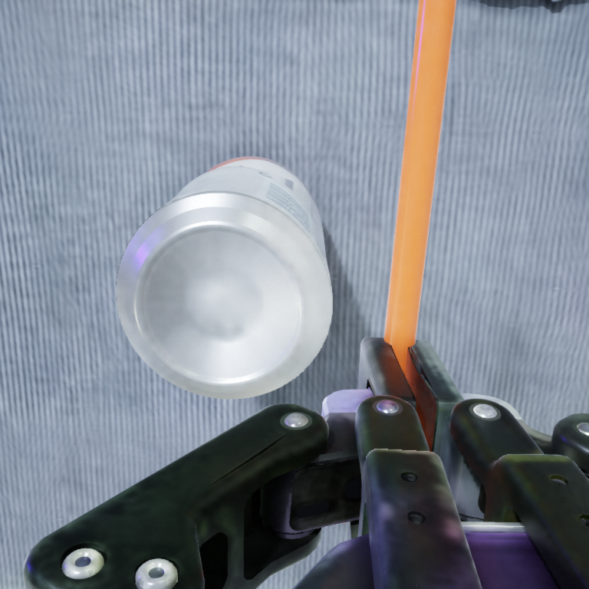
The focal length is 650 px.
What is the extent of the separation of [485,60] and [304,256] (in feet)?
0.505

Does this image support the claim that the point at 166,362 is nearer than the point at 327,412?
No

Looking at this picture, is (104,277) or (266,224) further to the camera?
(104,277)

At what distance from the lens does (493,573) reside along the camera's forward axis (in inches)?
3.45

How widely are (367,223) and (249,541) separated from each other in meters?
0.206

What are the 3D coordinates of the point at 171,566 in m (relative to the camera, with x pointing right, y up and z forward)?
(-0.015, -0.034, 0.080)

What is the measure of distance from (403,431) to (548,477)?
2.8 centimetres

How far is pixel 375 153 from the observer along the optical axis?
0.970 ft

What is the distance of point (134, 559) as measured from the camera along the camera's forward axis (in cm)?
8.3

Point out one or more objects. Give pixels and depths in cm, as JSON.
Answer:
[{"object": "can", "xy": [243, 238], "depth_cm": 18.5}, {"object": "straw", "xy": [433, 43], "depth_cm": 13.9}]

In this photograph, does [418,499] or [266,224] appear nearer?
[418,499]

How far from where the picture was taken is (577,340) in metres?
0.323

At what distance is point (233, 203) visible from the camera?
0.607 ft

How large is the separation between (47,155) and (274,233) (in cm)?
16.3

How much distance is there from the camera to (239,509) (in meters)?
0.104

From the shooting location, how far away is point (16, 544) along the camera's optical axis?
366 millimetres

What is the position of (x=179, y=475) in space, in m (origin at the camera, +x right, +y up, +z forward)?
(-0.018, -0.028, 0.101)

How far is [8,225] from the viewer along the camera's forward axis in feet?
1.013
